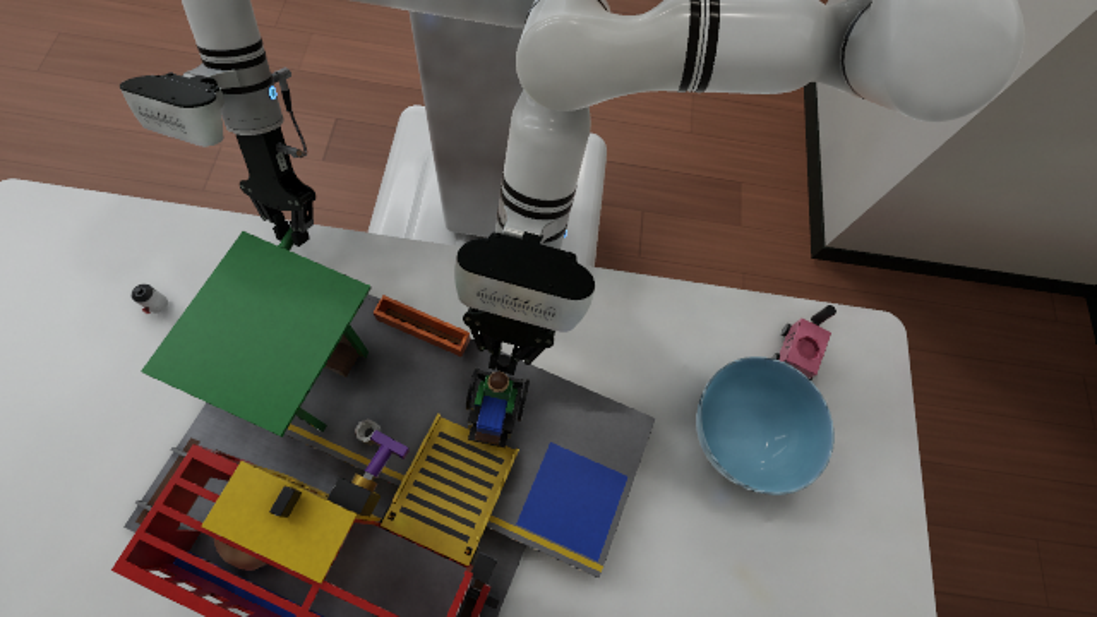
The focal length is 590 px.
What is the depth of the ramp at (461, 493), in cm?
60.3
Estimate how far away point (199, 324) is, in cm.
52.1
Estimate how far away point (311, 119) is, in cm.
169.8
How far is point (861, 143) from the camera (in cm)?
150.0
